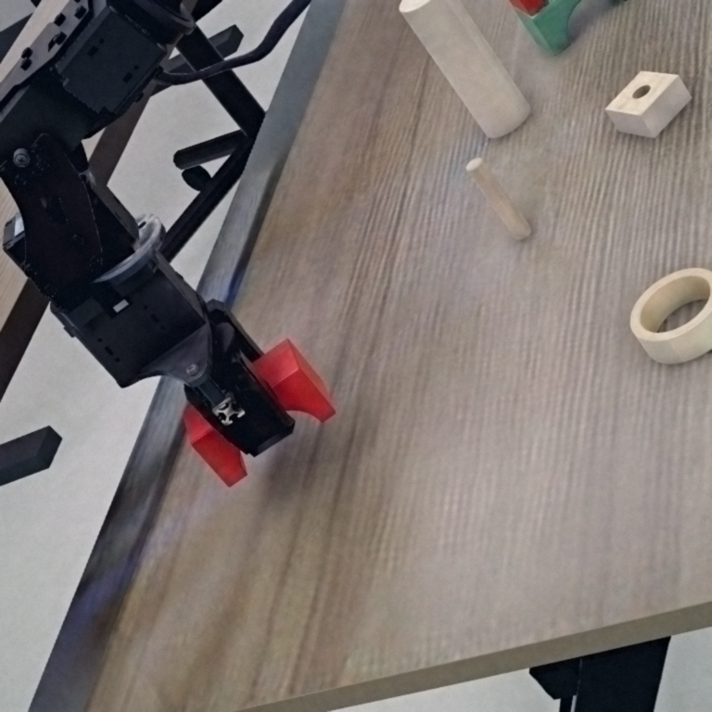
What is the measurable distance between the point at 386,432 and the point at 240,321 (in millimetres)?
190

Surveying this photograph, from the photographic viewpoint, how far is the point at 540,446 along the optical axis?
0.623 m

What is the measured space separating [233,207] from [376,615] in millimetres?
438

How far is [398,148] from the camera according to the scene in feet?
2.942

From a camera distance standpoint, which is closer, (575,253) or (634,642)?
(634,642)

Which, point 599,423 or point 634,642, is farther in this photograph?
point 599,423

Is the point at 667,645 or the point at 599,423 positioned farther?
the point at 599,423

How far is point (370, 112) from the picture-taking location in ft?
3.139

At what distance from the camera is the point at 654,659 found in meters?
0.541

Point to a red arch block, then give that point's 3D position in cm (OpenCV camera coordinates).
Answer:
(286,375), at (-3.0, 0.8, 66.0)

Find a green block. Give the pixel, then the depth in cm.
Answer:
(539,27), 85.0 cm

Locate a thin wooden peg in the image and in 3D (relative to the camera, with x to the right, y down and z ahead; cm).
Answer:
(498, 202), at (6.9, -7.4, 73.1)

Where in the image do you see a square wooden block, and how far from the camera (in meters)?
[648, 104], 0.733 meters

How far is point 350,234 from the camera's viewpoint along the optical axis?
856 mm

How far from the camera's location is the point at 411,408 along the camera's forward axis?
0.698 meters

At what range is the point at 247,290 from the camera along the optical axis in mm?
883

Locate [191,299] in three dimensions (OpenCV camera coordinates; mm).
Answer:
(-70, -24, 644)

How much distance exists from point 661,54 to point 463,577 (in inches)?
13.26

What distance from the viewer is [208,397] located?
619mm

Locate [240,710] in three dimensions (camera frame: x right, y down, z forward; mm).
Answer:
(-47, 146, 618)

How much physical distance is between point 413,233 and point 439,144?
0.264 ft
